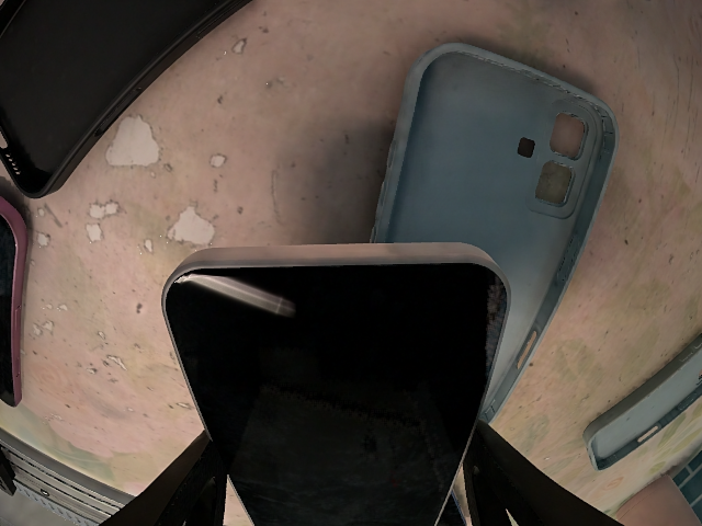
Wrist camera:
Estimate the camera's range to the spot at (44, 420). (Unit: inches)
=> 6.1 inches.
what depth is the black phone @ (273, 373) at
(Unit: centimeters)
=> 7.3 centimeters.
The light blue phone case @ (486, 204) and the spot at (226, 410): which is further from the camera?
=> The light blue phone case @ (486, 204).
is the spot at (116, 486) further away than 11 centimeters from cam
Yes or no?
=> Yes.
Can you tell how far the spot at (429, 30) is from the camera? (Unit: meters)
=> 0.089 meters.
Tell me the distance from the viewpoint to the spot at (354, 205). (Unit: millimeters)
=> 111 millimeters.
